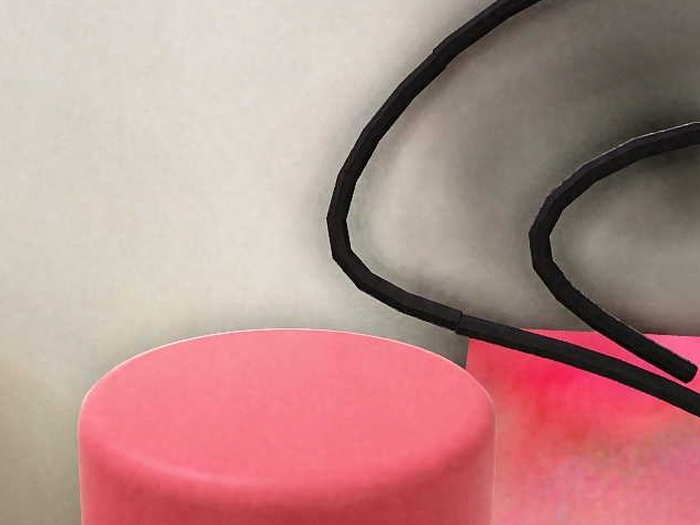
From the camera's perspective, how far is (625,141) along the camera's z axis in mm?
104

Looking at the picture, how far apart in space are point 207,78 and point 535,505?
61 millimetres

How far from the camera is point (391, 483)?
2.42 inches

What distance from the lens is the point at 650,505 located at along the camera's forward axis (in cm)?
10.5

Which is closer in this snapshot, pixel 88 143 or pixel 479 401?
pixel 479 401

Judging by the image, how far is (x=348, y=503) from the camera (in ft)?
0.20

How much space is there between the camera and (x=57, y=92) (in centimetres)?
10.8

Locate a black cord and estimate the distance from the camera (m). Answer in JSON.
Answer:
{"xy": [495, 14], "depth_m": 0.099}

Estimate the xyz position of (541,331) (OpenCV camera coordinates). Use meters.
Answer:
(0.021, 0.008, 0.105)

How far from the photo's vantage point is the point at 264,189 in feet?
0.36

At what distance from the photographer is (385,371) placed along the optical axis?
7.9cm

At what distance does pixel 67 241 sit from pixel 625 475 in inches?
2.73

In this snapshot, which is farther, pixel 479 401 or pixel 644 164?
pixel 644 164

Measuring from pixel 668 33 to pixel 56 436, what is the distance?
86 mm

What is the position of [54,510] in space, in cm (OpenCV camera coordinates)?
(-3.8, 3.2, 12.0)

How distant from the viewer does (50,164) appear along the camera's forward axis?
0.360 ft
